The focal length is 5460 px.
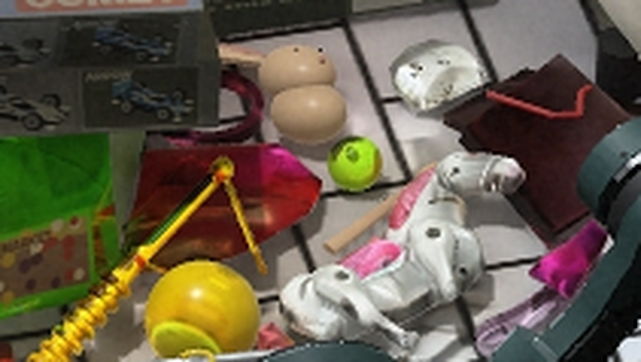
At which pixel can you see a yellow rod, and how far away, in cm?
[71,327], 291.9 cm

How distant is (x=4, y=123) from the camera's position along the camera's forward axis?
2895 millimetres

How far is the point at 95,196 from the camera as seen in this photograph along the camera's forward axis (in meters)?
2.928

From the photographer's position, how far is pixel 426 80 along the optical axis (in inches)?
121.86

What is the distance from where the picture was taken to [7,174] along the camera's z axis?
2.899m

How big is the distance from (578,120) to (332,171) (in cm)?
14.5

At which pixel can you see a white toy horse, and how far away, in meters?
(429,232), 2.959 meters

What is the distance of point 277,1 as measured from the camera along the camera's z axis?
124.65 inches

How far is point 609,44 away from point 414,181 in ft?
0.500

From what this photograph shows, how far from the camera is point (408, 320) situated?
2955 mm

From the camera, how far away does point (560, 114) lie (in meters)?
3.070

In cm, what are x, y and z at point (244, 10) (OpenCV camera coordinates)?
(-4.4, -9.8, 316.3)

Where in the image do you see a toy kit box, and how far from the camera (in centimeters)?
[80, 98], 289.8 centimeters

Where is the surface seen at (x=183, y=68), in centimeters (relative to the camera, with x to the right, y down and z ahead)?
(-7.3, -6.0, 290.2)

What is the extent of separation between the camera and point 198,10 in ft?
9.414
